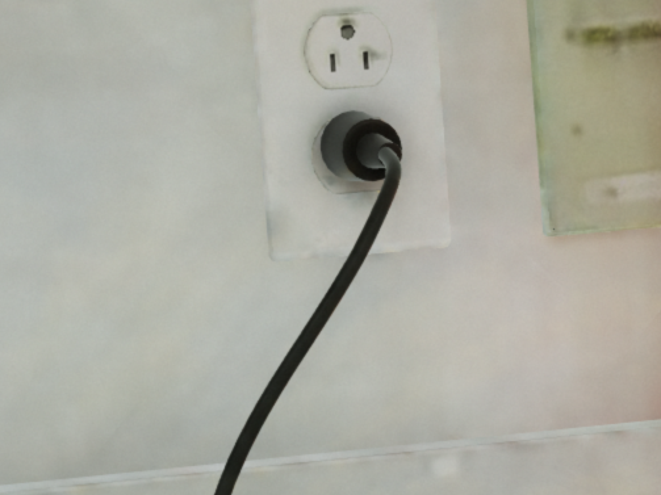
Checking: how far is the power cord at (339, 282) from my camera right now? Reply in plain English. It's 80.6 centimetres away.
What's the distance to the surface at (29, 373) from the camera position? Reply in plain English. The camera is 90.1 centimetres from the surface at (29, 373).
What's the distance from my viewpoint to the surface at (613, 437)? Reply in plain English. It's roughly 92.9 centimetres from the lens.
